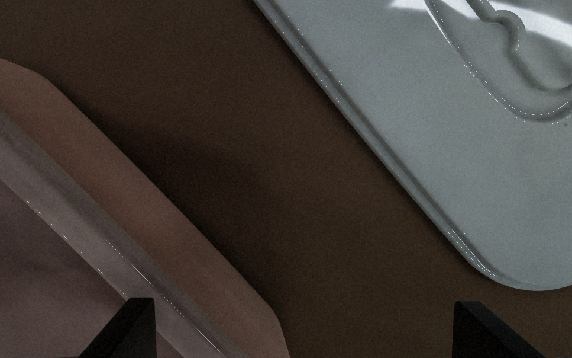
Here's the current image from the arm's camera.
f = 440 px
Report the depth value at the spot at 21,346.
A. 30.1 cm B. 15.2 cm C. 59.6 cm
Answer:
A
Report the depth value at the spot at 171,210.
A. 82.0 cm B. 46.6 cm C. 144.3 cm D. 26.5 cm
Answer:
D
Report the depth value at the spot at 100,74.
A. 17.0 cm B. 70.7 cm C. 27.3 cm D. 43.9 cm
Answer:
C
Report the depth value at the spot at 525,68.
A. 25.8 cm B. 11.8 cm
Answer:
A
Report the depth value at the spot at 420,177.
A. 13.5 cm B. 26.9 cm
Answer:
B
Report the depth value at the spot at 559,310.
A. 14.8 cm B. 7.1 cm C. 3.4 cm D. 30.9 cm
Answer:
D
